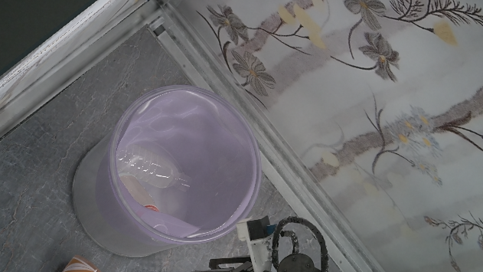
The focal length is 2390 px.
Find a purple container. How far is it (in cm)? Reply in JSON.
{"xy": [219, 198], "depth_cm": 395.5}
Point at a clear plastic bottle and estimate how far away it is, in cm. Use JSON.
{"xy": [126, 157], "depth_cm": 409.6}
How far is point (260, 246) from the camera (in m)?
3.767
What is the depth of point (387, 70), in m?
3.885
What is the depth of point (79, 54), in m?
4.187
